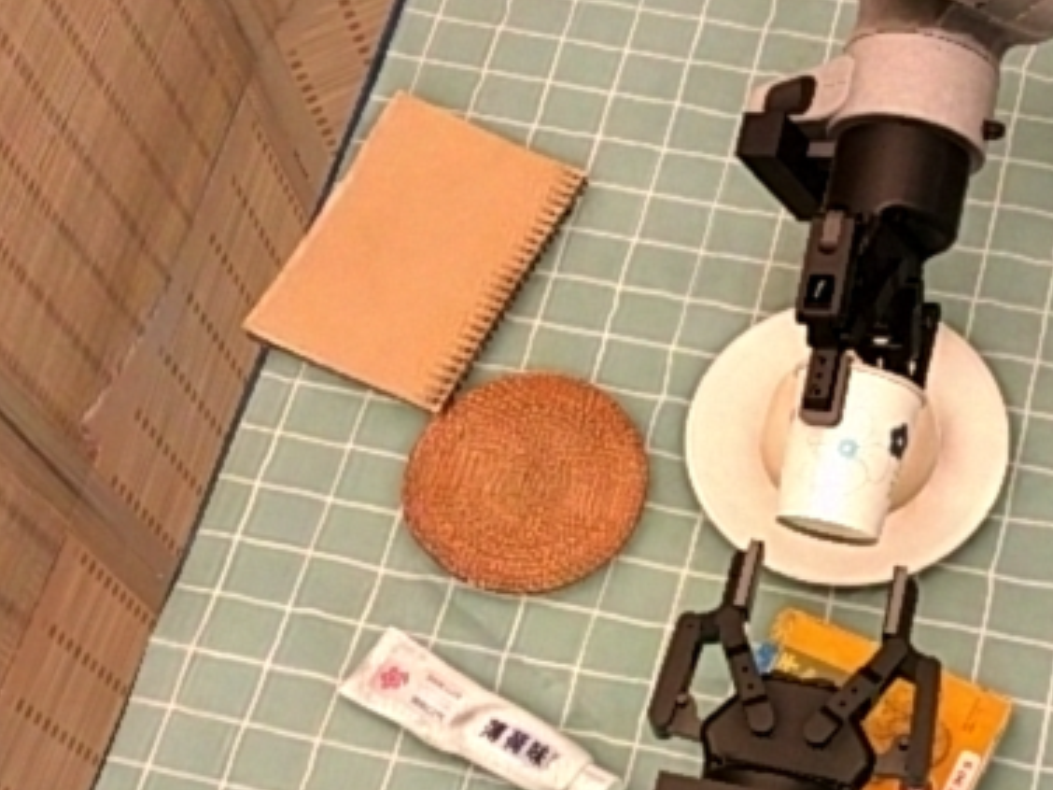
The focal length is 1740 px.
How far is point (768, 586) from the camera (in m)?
1.086
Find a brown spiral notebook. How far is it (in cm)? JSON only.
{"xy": [407, 303], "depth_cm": 116.6}
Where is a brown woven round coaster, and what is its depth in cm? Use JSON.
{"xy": [550, 488], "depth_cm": 111.1}
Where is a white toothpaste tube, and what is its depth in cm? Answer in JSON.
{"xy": [432, 696], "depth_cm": 105.0}
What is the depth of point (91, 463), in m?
1.498
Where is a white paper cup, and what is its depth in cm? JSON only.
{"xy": [827, 466], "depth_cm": 88.1}
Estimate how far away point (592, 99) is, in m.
1.243
